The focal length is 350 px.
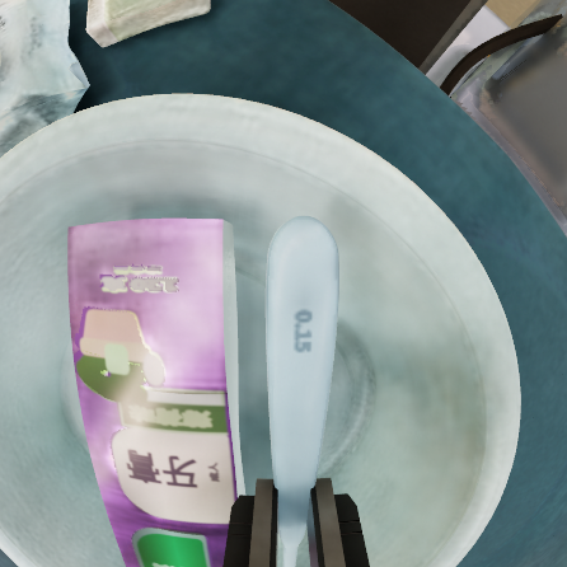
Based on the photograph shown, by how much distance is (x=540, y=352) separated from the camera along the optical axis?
0.596ft

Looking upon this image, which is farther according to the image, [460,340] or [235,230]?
[235,230]

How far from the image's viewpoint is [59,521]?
0.134 m

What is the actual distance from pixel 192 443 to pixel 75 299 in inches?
2.43

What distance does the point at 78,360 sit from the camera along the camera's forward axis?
0.103 m

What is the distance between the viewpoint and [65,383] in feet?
0.574

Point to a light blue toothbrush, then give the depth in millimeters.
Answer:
(295, 258), 66 millimeters

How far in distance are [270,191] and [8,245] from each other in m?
0.106

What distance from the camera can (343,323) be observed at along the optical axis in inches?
6.79

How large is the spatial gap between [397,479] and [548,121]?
1.153 feet

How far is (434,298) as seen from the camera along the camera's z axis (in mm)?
100

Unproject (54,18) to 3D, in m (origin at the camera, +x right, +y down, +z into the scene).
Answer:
(-0.139, -0.158, 0.133)

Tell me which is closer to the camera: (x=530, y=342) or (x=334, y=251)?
(x=334, y=251)

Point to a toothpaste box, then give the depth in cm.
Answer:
(143,418), 10.4 cm

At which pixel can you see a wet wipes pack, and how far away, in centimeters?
(8, 45), 11.8 centimeters

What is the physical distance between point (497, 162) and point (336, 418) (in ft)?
0.576

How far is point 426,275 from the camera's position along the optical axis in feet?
0.315

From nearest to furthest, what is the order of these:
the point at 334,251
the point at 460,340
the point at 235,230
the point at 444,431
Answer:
1. the point at 334,251
2. the point at 460,340
3. the point at 444,431
4. the point at 235,230

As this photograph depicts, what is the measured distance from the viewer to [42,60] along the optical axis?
0.128m

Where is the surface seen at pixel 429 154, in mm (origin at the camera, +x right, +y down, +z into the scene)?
(80, -70, 170)
